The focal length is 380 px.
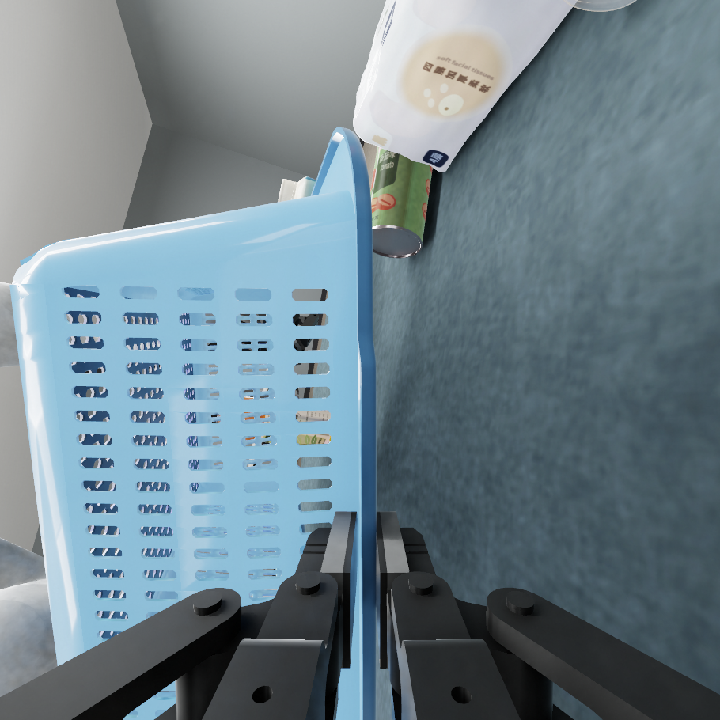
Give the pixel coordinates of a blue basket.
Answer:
(207, 251)

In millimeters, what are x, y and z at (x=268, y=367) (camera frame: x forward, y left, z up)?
(415, 98, -9)

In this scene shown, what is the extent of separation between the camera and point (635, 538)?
0.498ft

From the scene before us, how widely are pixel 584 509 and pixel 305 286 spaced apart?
0.166m

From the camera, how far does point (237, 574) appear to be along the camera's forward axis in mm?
121

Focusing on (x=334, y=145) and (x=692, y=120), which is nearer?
(x=334, y=145)

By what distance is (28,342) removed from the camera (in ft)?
0.384

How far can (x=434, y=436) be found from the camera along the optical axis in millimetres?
332

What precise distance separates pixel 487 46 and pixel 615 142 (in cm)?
15.8

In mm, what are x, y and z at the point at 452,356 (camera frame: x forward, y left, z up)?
(331, -80, 2)

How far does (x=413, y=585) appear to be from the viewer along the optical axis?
7.5 cm

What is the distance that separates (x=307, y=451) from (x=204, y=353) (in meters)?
0.042

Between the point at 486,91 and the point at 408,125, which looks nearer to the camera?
the point at 486,91

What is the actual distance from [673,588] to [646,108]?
0.715ft

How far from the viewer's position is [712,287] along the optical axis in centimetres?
14.6

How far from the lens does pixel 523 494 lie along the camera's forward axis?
0.711ft

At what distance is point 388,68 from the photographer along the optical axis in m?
0.331
